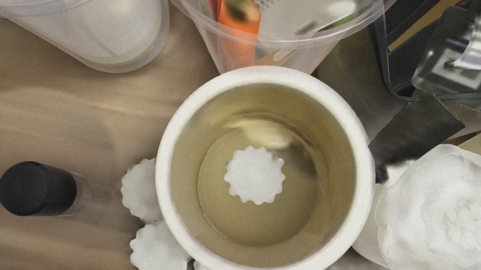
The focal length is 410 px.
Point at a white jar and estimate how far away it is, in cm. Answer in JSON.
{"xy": [323, 154], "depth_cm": 18.9}
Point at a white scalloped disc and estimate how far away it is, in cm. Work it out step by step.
Pixel: (263, 170)
Edges: (225, 173), (284, 176)
Size in pixels = √((284 - 225)² + (176 - 173)²) = 59 px
Real size ≈ 3.0 cm
Distance = focal length · real size / size in pixels = 410 · 3.0 / 59 = 20.8 cm
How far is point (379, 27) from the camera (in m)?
0.135
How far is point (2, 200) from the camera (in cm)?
16.9
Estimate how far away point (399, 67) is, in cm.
18.6
